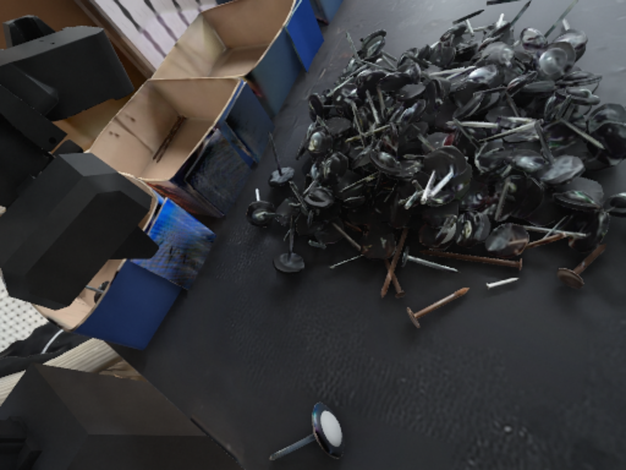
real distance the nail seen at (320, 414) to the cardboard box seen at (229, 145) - 26 cm
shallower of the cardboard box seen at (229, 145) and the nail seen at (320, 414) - the nail
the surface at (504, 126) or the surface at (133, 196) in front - the surface at (133, 196)
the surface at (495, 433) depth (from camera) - 20 cm
